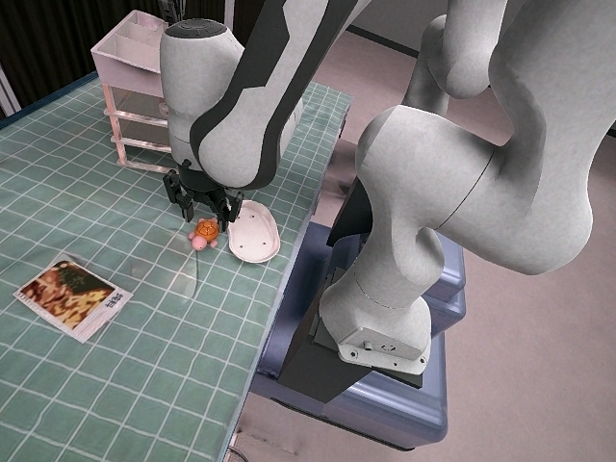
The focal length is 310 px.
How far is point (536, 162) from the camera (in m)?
0.260
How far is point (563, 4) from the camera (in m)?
0.212
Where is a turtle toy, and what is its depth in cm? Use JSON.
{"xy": [211, 226], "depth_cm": 61.3}
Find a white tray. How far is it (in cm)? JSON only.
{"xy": [255, 238], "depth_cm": 65.8}
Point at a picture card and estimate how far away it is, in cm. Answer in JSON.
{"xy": [62, 299], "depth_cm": 48.8}
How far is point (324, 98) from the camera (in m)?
1.132
